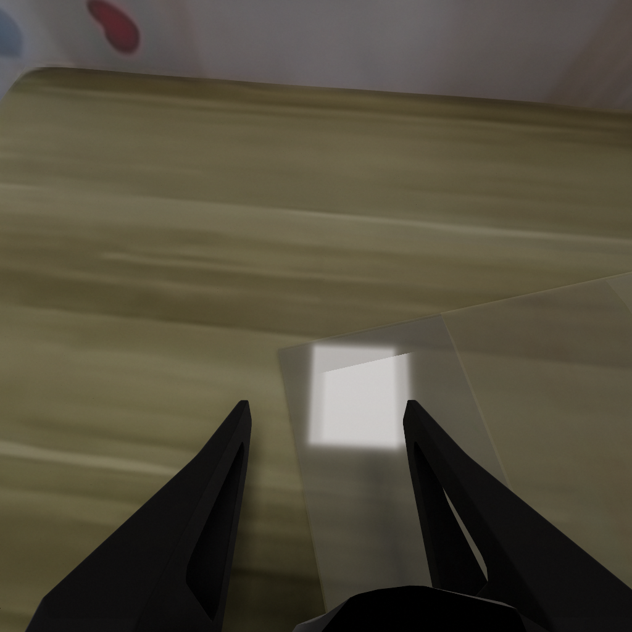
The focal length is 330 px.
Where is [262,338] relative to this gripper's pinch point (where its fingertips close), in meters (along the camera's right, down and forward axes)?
(-0.036, -0.024, 0.063)

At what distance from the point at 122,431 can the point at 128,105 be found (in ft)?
0.833

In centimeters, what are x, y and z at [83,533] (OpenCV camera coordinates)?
(-11.2, 10.4, 15.8)

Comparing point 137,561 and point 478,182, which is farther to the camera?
point 478,182

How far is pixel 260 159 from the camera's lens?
24.4 cm

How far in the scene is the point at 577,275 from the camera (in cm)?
20.8

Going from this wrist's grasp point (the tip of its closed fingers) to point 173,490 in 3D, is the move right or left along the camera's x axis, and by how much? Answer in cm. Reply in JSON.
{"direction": "left", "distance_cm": 4.0}

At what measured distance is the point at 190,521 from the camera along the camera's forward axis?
0.074 meters

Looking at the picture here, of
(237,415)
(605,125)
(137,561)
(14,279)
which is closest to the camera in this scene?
(137,561)

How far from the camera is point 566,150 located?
247 millimetres

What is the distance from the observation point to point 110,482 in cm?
16.6

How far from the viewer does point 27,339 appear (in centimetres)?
19.3

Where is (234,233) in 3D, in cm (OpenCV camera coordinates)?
(-5.5, -5.5, 22.0)

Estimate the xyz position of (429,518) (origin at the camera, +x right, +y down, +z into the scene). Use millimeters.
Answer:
(37, 66, 108)

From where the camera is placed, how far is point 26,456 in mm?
170

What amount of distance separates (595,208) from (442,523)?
240 mm

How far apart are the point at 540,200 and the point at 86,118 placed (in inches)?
13.76

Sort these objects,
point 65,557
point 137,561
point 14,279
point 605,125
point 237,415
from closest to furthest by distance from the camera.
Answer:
point 137,561 → point 237,415 → point 65,557 → point 14,279 → point 605,125

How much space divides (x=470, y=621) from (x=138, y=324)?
21.4 centimetres

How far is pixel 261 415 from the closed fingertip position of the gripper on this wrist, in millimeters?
60

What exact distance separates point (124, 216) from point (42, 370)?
0.109 metres

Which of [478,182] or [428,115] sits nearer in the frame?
[478,182]

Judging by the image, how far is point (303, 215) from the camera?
0.226m

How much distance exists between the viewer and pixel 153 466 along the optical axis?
0.168 meters

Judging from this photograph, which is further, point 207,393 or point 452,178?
point 452,178

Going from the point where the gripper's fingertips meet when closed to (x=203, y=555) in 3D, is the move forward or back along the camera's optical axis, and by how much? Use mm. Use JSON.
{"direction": "back", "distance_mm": 28}

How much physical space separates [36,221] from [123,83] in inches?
5.66
